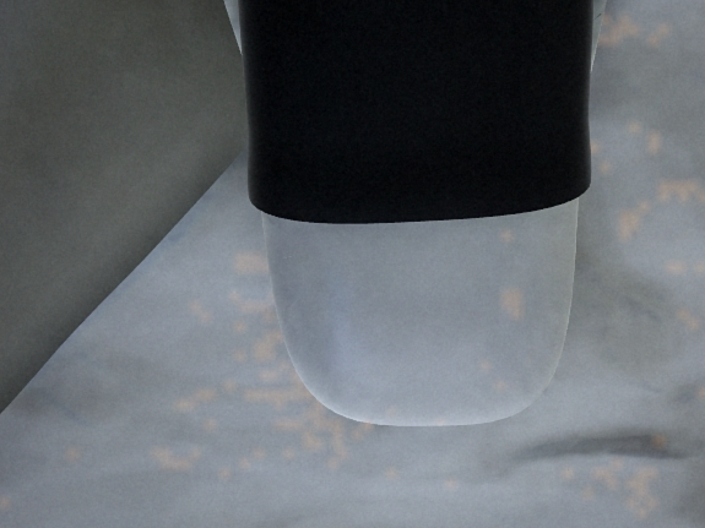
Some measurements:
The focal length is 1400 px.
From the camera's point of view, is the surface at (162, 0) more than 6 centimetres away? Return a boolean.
True
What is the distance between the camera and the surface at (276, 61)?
7 centimetres
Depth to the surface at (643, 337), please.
14 centimetres
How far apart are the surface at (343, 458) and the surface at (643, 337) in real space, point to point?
3 centimetres
